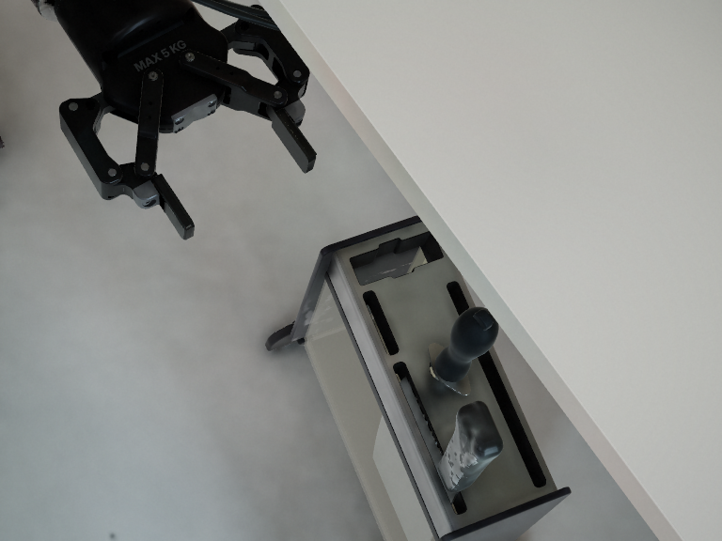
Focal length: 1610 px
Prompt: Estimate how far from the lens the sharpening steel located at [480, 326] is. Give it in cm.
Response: 91.6

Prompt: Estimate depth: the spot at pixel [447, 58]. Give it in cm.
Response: 73.0

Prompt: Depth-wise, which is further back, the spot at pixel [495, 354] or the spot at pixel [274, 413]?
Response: spot at pixel [274, 413]

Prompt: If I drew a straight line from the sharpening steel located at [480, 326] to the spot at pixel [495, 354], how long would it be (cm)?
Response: 11.0

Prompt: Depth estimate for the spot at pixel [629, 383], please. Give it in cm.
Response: 68.8

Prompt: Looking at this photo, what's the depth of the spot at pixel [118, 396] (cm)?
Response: 119.1

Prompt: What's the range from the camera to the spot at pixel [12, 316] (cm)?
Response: 120.1

